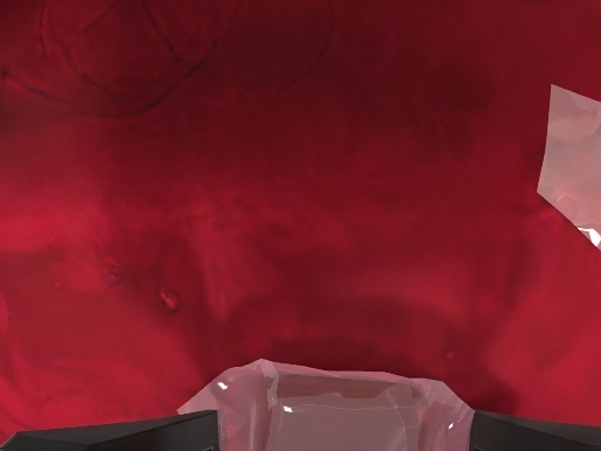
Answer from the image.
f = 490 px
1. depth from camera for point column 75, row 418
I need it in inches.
6.1 inches
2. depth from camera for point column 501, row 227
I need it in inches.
5.0 inches
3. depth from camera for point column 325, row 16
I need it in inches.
5.3 inches
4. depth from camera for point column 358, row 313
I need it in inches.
5.4 inches
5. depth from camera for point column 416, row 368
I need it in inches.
5.5 inches
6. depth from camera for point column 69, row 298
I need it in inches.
5.8 inches
